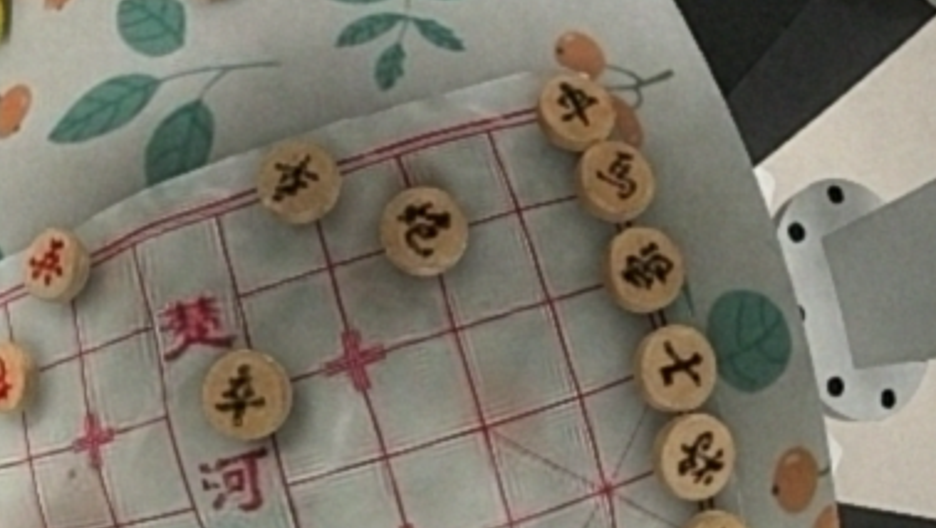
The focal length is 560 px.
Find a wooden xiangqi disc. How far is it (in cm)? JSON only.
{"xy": [241, 392], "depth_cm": 15.1}
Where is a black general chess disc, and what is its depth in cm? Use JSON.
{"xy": [682, 452], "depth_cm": 14.1}
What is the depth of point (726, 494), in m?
0.148
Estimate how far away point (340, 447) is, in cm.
15.8
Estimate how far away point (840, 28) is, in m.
0.228
